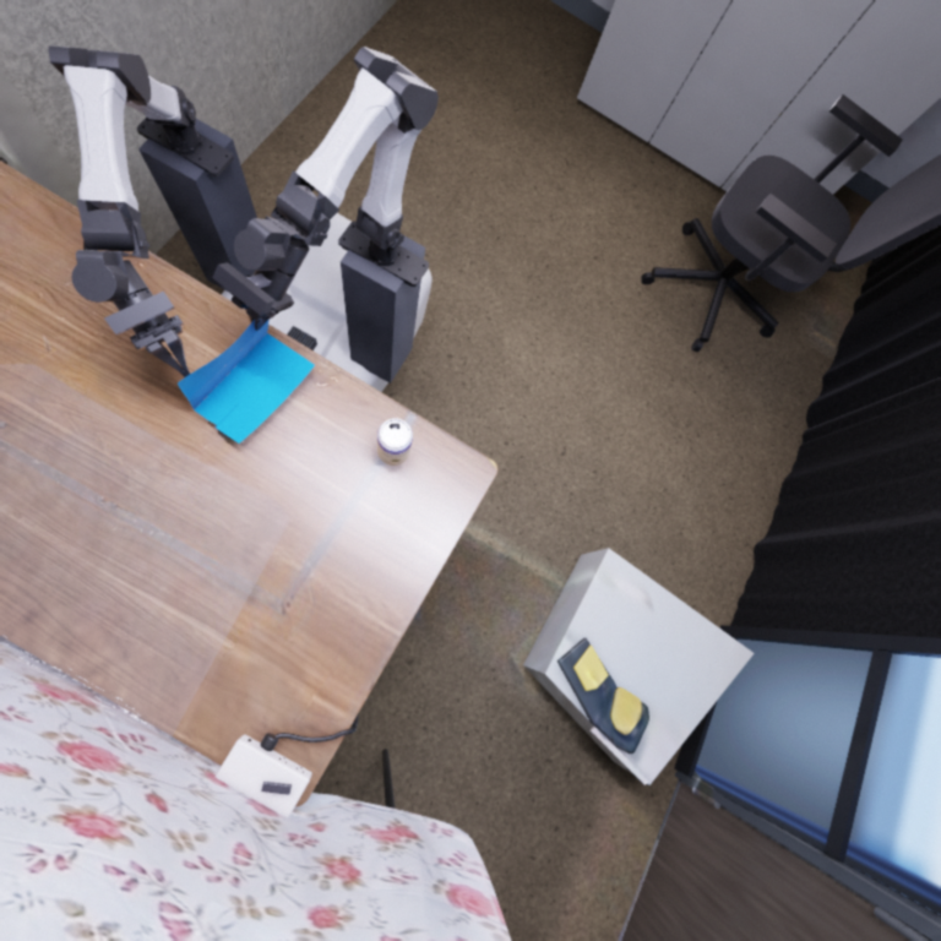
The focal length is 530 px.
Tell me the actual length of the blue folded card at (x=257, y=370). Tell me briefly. My estimate is 214 millimetres.
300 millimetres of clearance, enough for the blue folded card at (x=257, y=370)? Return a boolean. true
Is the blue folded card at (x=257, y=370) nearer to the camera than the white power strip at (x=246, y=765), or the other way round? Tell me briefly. The white power strip.
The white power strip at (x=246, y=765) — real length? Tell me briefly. Around 138 millimetres, longest side.
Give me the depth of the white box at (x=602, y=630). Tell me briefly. The white box at (x=602, y=630) sits about 1679 millimetres away.
